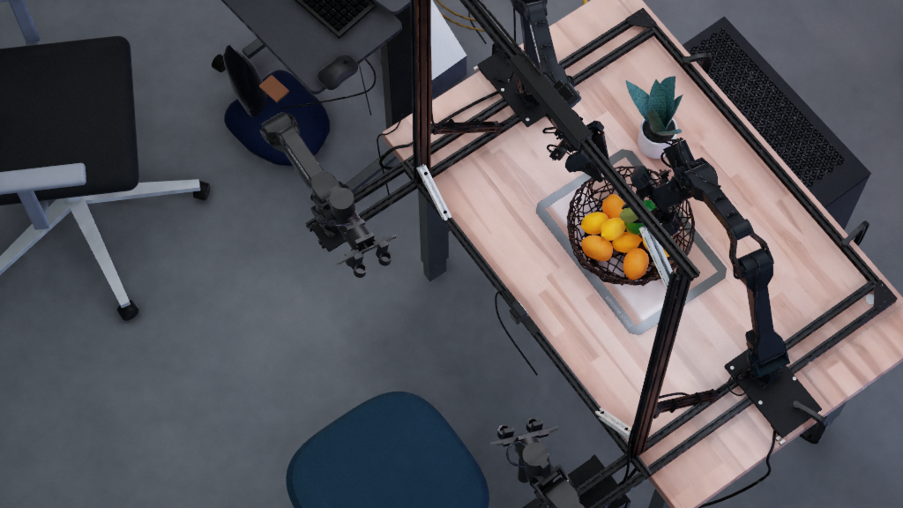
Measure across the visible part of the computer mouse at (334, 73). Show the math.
Real span ≈ 10.6 cm
Edges: (321, 84), (353, 59)
Span in the image = √((353 − 321)² + (84 − 59)²) = 41 px
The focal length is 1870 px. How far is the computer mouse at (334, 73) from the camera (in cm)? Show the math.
Depth = focal length × real span ÷ span in the image = 1870 × 10.6 ÷ 41 = 483.5 cm
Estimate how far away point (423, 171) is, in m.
4.573
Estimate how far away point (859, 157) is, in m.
5.643
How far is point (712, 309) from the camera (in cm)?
455.3
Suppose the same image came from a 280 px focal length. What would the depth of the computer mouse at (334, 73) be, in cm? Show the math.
Depth = focal length × real span ÷ span in the image = 280 × 10.6 ÷ 41 = 72.4 cm
